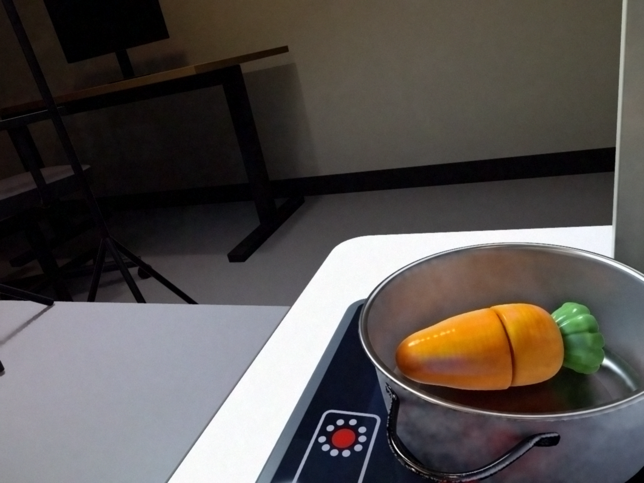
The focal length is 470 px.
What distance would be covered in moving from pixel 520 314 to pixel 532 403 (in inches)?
1.60

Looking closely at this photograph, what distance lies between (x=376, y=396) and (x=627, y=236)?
159 mm

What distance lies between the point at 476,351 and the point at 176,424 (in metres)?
0.32

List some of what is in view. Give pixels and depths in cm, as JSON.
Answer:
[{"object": "orange toy carrot", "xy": [469, 357], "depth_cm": 20.0}]

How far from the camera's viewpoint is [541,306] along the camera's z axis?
24.3cm

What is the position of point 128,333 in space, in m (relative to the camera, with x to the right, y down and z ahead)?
(-0.245, 0.116, 0.593)

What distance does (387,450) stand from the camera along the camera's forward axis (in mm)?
202

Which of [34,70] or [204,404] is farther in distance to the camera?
[34,70]

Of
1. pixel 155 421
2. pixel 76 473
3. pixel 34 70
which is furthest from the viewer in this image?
pixel 34 70

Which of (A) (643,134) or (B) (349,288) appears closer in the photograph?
(A) (643,134)

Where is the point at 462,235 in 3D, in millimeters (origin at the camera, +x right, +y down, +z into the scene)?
(116, -5, 387)

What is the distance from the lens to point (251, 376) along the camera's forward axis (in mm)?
273

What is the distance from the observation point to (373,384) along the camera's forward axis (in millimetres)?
241

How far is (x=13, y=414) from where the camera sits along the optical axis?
19.08 inches

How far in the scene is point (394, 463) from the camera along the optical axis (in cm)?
19.5

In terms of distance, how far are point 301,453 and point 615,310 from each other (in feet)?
0.51

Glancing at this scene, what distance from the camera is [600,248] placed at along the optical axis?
1.066ft

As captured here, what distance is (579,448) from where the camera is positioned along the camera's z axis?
0.482 feet
